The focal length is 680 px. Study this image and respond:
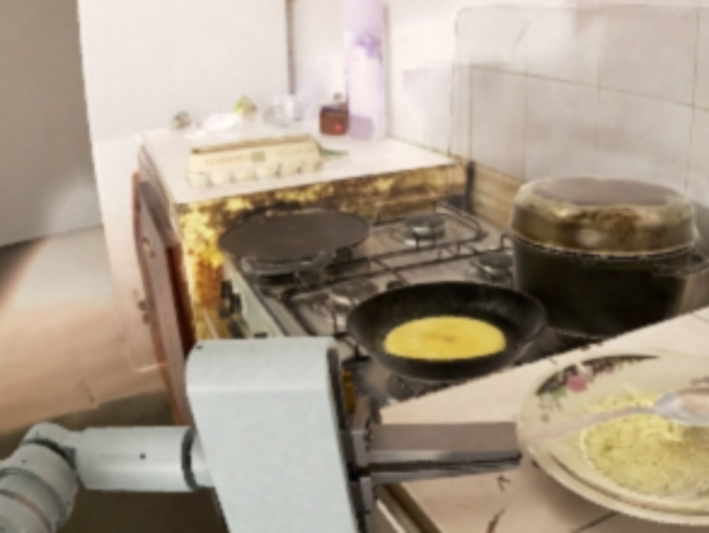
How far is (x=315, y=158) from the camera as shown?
1.420 meters

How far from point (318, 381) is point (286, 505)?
92 mm

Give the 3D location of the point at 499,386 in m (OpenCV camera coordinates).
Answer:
(0.126, 0.104, 0.576)

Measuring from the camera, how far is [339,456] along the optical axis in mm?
383

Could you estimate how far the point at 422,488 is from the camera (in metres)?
0.457

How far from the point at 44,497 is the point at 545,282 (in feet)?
1.941

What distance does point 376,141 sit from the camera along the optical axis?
1759 mm

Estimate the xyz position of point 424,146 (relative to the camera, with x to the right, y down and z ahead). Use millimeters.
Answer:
(166, -290, 1623)

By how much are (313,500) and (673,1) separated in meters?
0.825

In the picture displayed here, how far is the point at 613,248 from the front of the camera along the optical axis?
722 millimetres

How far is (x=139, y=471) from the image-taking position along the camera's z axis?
0.408 metres

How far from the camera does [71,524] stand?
1720 mm

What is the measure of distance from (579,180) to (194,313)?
825 mm

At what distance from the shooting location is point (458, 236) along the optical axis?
1297 millimetres
